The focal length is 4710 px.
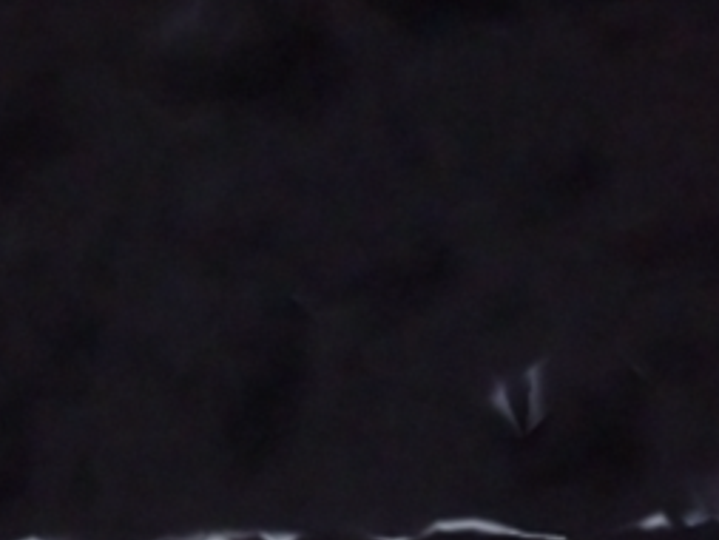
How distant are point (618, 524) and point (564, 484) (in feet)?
0.04

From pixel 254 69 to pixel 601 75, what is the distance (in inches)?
2.20

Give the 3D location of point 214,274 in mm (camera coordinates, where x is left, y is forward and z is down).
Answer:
(21, 695, 1)

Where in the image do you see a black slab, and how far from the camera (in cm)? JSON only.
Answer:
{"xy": [655, 191], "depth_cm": 69.7}

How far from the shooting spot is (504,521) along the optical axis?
65.6cm

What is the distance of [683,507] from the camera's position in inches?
25.78

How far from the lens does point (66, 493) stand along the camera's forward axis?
2.185ft

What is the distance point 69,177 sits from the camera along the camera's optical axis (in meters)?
0.71

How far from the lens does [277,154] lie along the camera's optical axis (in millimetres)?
707

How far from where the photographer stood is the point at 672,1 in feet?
2.37

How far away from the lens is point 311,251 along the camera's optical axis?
2.285 ft

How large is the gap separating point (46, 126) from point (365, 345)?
6.9 centimetres

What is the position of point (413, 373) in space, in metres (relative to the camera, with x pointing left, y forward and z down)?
(-0.008, 0.676, 0.015)

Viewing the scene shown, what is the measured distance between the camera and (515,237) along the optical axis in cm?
69.2

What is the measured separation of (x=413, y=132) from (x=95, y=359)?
6.3cm
